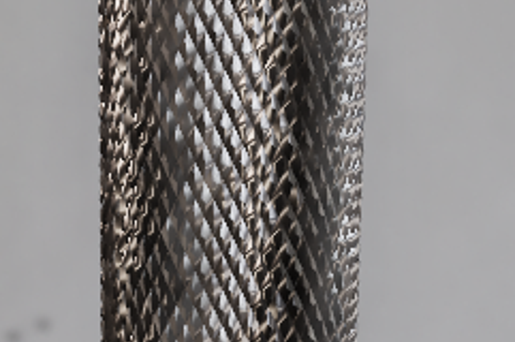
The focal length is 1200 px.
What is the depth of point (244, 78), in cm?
10.2
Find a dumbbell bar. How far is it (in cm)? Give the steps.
Location: (251, 137)
Endpoints: (100, 232), (360, 232)
Size in the image = 360 - 100 = 260 px
True size: about 2.4 cm
Distance = focal length * true size / size in the image = 1200 * 2.4 / 260 = 11.1 cm
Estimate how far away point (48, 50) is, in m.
0.167
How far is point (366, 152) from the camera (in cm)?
17.9
